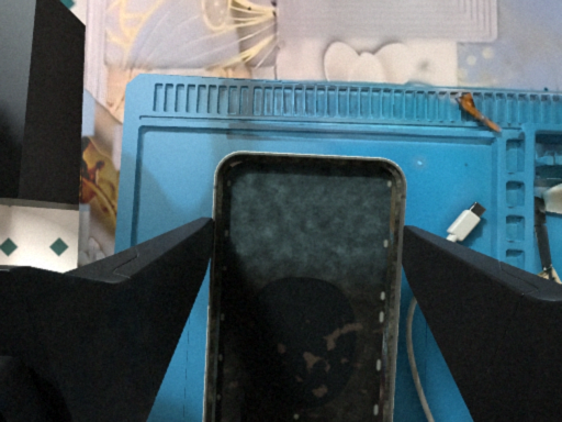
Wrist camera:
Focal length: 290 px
<question>Depth estimate for the slender black strip at 538,219, please. Measure in m. Tell me briefly.</question>
<answer>0.162 m or so.</answer>
<question>How far into the scene is the orange flex strip at 464,102, counting from the camera in m? Answer in a sentence.</question>
<answer>It's roughly 0.162 m from the lens.</answer>
<question>Camera distance of the white charging cable at 464,223 in m? Tell me briefly.</question>
<answer>0.157 m from the camera.</answer>
<question>ok so the spot at pixel 130,259 and the spot at pixel 72,53, which one is further away from the camera in this shot
Answer in a sentence.</question>
<answer>It would be the spot at pixel 72,53.</answer>
<question>From the camera, how far is the spot at pixel 155,325 in m? Answer in a sentence.</question>
<answer>The depth is 0.071 m.</answer>
